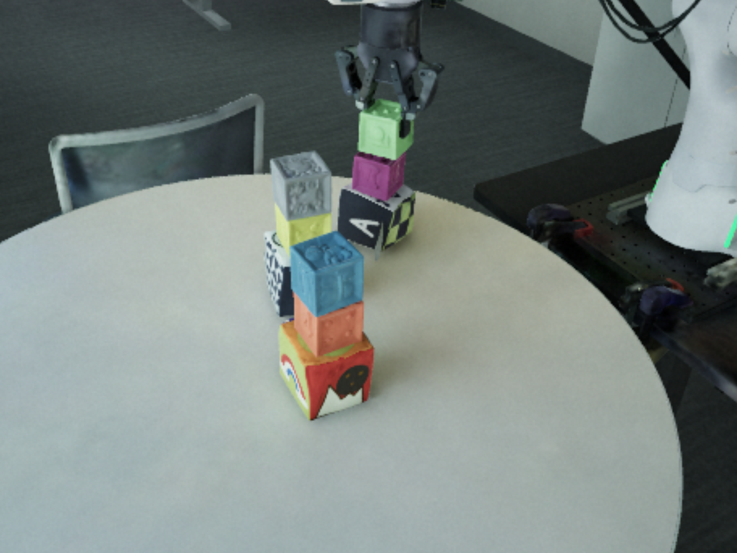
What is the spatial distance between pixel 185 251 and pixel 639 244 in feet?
2.27

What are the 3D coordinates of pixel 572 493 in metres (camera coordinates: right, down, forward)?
(0.200, 0.212, 0.789)

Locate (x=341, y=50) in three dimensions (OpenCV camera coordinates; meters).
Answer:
(-0.034, -0.284, 0.988)

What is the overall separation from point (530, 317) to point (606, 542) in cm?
32.2

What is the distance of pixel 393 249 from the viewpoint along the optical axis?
1.11 meters

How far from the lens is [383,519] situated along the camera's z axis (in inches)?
29.90

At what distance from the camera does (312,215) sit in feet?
3.04

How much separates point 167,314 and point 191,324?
1.47 inches

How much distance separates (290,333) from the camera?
84.5 cm

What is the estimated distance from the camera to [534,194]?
1.38 meters

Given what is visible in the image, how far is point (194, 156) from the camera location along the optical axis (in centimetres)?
160.3

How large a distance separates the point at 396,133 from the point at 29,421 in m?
0.54

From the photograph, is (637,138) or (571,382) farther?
(637,138)

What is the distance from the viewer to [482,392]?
897 millimetres

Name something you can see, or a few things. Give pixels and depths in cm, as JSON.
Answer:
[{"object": "orange block", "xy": [328, 330], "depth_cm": 81.0}, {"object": "green block", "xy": [383, 117], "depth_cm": 99.7}, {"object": "blue block", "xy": [319, 285], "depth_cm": 76.8}, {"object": "multicoloured number block", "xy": [330, 382], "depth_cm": 83.1}, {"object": "grey block", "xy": [298, 185], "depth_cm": 89.7}]

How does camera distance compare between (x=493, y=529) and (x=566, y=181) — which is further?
(x=566, y=181)

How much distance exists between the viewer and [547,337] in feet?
3.20

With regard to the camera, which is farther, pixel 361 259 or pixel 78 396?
pixel 78 396
